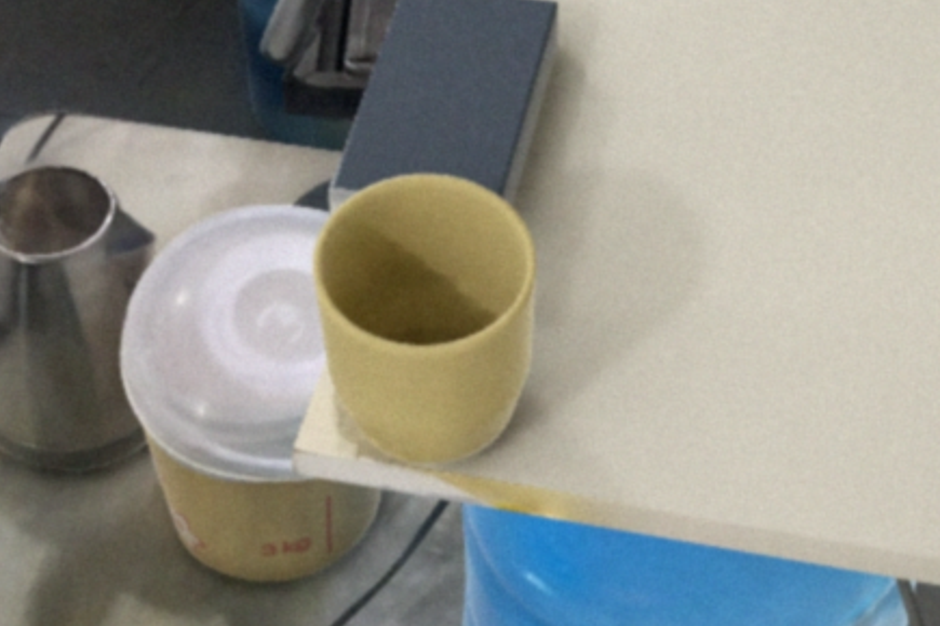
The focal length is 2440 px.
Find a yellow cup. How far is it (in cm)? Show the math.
Pixel: (446, 346)
Edges: (424, 174), (424, 463)
Apparent size = 463 - 174 = 289 px
Actual size ~ 10.7 cm
Depth = focal length * actual size / apparent size = 2440 * 10.7 / 289 = 90.3 cm
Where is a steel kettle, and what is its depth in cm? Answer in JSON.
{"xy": [27, 268], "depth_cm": 167.8}
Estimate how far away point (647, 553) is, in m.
1.262
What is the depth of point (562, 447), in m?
0.925
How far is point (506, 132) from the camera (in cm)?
101.6
